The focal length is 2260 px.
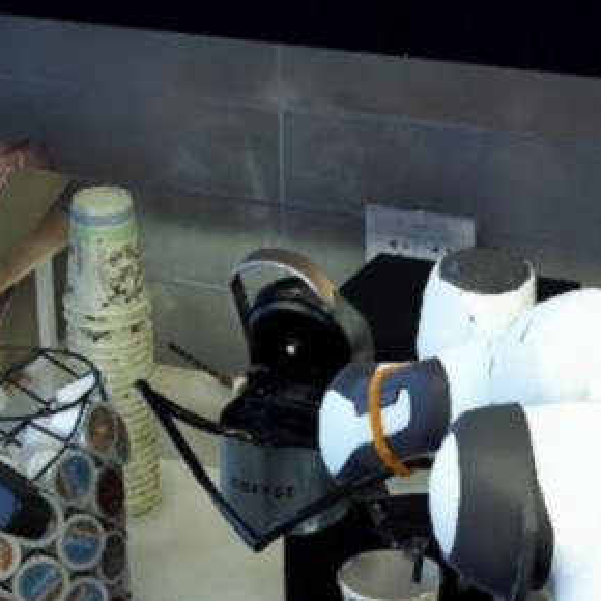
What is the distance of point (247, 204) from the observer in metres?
2.336

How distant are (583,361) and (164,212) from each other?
1.130 metres

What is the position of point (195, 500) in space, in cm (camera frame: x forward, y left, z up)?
(238.4, 11.0, -21.1)

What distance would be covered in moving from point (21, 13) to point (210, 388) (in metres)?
0.597

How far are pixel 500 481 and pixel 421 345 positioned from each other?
501 mm

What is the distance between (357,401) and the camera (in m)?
1.582

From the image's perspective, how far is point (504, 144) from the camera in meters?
2.194

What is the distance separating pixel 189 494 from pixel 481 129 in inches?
20.20

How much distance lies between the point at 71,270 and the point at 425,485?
0.721 m

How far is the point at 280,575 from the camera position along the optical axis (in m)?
2.235

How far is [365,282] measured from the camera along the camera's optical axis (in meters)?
2.071

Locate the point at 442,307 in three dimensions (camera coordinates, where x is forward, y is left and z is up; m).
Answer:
(1.669, -0.105, -0.005)

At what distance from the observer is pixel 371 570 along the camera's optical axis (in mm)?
1963

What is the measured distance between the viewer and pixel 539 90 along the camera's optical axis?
2158 millimetres

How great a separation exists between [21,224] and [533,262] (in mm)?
508

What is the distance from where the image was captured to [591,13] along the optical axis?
174.2 cm

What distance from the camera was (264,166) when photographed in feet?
7.585

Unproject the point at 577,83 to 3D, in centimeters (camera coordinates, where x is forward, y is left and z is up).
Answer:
(214.0, -26.2, 20.5)
